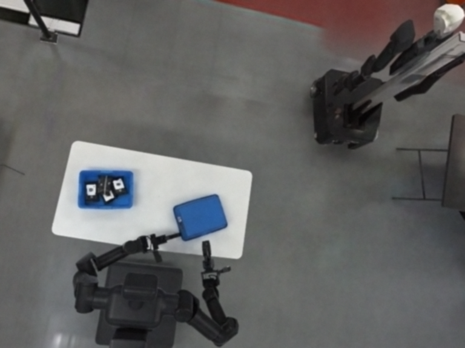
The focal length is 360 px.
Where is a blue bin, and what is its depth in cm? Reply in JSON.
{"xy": [194, 219], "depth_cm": 223.8}
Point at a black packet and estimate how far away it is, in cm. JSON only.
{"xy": [89, 196], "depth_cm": 221.5}
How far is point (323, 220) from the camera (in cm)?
334.3
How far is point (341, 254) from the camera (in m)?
3.32
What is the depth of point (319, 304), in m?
3.20
